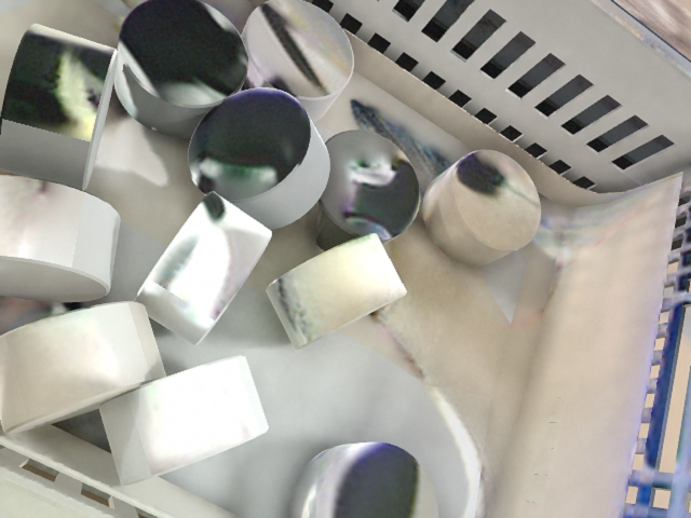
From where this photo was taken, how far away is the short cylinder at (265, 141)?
26.1 cm
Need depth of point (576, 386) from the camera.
29.9 cm
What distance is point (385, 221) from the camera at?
29.0 cm
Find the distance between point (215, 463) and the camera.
26.0 cm
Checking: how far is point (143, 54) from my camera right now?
26.6 cm
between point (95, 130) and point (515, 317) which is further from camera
Point (515, 317)
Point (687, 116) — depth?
29.8 cm
